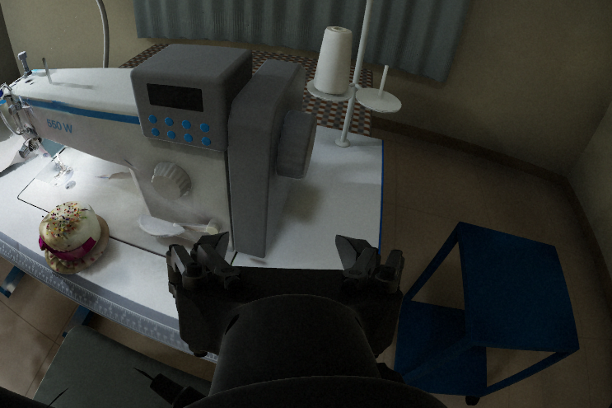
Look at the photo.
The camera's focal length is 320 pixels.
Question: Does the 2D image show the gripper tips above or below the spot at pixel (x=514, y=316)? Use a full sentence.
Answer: The gripper tips appear above the spot at pixel (x=514, y=316) in the 2D image.

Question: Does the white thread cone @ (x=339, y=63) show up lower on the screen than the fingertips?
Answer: No.

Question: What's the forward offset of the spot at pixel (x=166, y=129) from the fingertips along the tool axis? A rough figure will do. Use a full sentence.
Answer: Along where the gripper points, the separation between its tips and the spot at pixel (x=166, y=129) is 3 inches.

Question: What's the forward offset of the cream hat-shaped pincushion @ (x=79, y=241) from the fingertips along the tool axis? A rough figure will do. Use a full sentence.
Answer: Along where the gripper points, the separation between its tips and the cream hat-shaped pincushion @ (x=79, y=241) is 6 inches.

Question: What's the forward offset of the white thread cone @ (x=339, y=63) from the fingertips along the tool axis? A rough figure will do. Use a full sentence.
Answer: Along where the gripper points, the separation between its tips and the white thread cone @ (x=339, y=63) is 10 inches.

